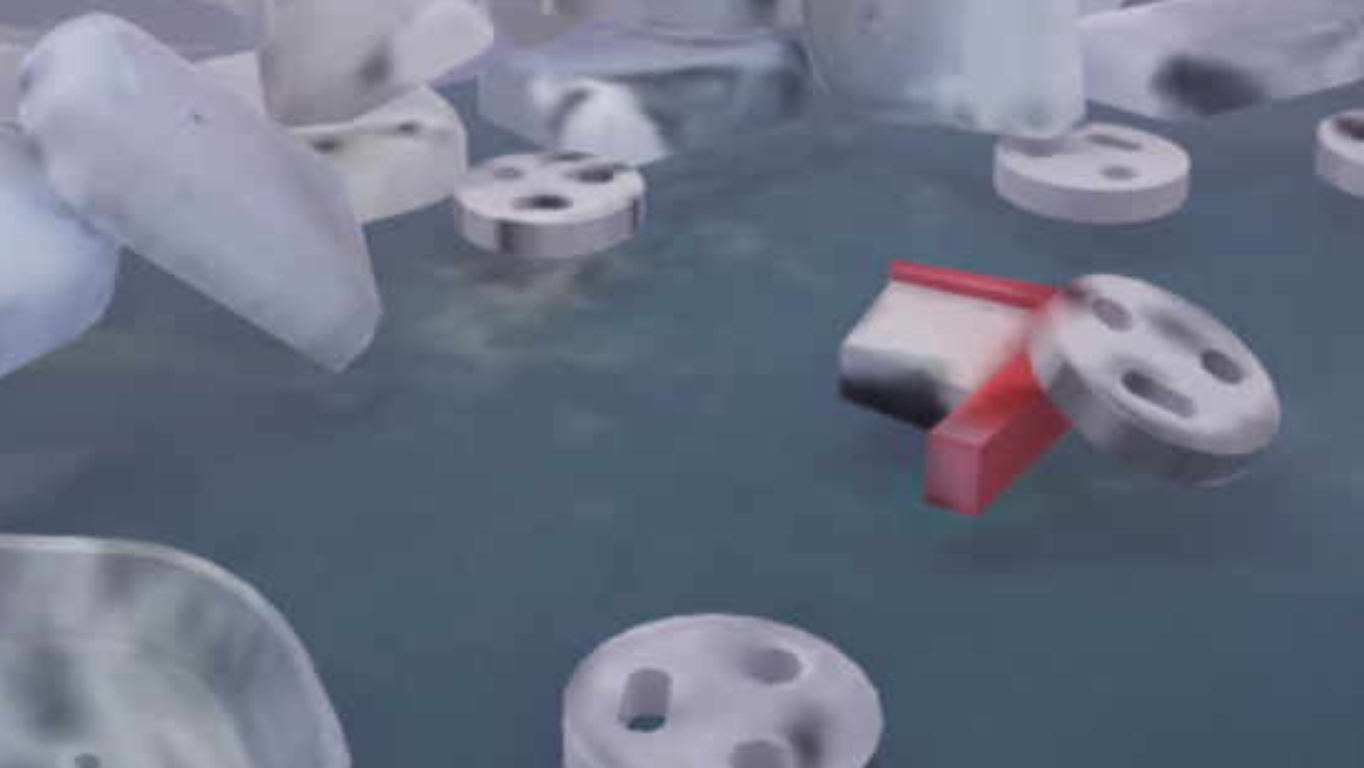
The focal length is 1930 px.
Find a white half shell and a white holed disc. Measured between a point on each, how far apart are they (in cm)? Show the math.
White half shell: pixel (996, 38), depth ≈ 18.1 cm
White holed disc: pixel (779, 706), depth ≈ 10.7 cm
Difference across the image ≈ 5.2 cm
Depth difference = 18.1 - 10.7 = 7.4 cm
Straight-line distance = sqrt(difference across the image^2 + depth difference^2) = sqrt(5.2^2 + 7.4^2) = 9.0 cm
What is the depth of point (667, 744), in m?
0.10
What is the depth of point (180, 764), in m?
0.10
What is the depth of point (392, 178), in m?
0.17
